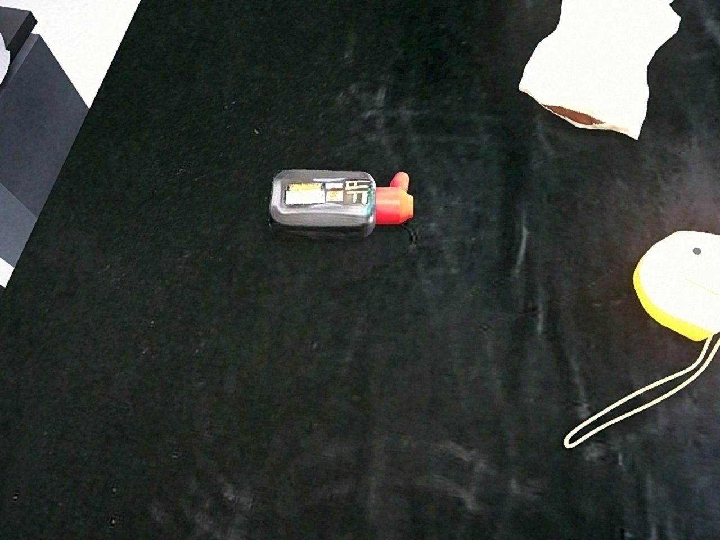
Depth estimate for the tape measure at pixel x=673, y=284, please. [m]
0.390 m

Is it more than 0.22 m from the camera to the bottle at pixel x=336, y=200?
yes

The bottle at pixel x=336, y=200 from the tape measure at pixel x=673, y=284, distance, in m?
0.240 m

Which is closest to the camera between pixel x=107, y=432 and the white spouted pouch at pixel x=568, y=64?
pixel x=107, y=432

